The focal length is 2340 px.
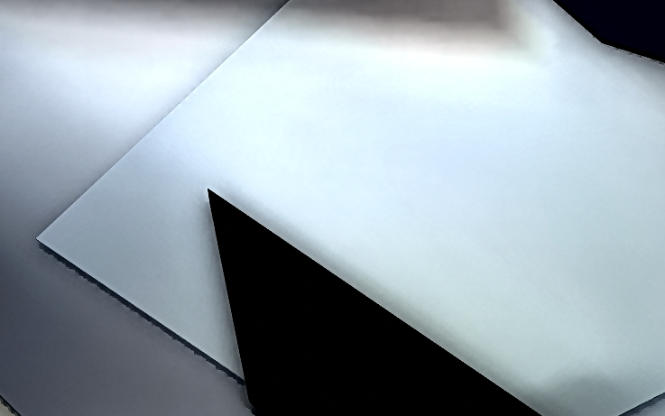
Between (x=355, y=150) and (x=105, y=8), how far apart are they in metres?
0.142

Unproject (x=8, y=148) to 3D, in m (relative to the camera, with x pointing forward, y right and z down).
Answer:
(0.965, -0.133, -0.024)

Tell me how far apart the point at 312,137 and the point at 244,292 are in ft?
0.297

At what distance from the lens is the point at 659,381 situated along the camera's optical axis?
0.864 m

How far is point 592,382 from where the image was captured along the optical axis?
0.866 m

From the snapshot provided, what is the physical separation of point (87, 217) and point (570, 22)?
220 millimetres

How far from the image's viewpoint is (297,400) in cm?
85.5

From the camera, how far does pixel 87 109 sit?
0.976 meters

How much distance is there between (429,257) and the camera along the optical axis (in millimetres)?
908

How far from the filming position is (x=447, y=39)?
98.2cm

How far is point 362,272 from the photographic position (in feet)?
2.969

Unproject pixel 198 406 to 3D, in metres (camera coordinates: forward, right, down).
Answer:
(0.872, -0.050, 0.074)

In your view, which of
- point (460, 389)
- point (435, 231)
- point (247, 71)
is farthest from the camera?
point (247, 71)

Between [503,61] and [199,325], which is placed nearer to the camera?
[199,325]

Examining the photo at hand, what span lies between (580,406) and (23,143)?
0.263 meters

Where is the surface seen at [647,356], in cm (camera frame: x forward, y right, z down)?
(87.2, 11.7, 5.5)

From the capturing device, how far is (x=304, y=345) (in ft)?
2.859

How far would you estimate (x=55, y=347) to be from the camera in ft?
2.935

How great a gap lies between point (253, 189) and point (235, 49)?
0.274ft

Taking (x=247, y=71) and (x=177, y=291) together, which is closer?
(x=177, y=291)

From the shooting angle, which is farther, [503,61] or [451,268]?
[503,61]

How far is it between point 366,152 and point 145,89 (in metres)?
0.103

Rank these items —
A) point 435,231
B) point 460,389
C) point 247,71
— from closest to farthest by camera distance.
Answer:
point 460,389, point 435,231, point 247,71
